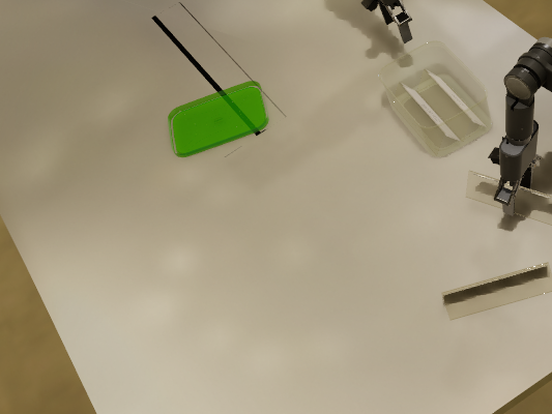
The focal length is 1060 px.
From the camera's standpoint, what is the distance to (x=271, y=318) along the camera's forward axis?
2.061 meters

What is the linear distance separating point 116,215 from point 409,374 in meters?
0.826

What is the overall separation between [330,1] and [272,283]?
846 mm

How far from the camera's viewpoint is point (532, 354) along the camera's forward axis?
6.007ft

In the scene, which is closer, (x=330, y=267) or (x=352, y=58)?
(x=330, y=267)

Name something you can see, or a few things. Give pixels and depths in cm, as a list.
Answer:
- clear plastic container (423,56): 228.6 cm
- green plastic lid (209,121): 247.7 cm

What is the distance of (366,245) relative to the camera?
6.889ft

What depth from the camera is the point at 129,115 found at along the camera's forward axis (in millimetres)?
2588

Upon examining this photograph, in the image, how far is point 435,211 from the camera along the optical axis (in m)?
2.098

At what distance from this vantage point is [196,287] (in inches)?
85.54

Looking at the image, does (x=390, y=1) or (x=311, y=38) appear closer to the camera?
(x=390, y=1)

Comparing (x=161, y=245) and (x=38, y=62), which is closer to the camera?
(x=161, y=245)

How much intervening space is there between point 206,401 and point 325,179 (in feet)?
1.806

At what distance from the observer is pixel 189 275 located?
2.199 metres

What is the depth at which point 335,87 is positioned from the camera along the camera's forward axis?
7.937 ft

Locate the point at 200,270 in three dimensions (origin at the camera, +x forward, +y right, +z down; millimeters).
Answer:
(2198, -157, 132)

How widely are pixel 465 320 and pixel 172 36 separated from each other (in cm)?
120.9

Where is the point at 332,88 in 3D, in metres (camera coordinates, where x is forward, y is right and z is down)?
(2.419, 0.131, -0.272)
